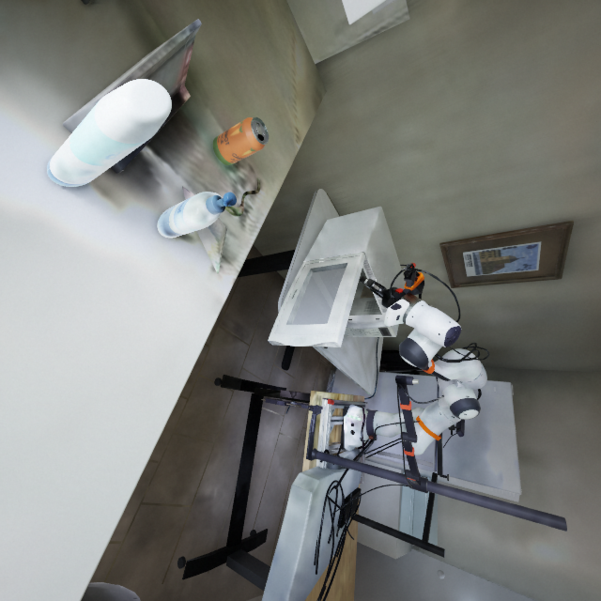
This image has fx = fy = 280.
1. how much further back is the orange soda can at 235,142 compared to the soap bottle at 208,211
0.132 meters
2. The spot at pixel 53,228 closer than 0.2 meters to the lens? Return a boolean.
false
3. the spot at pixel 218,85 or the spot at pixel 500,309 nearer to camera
the spot at pixel 218,85
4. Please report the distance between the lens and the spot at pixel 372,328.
1.413 meters
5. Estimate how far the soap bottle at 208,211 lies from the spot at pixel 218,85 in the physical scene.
0.416 meters
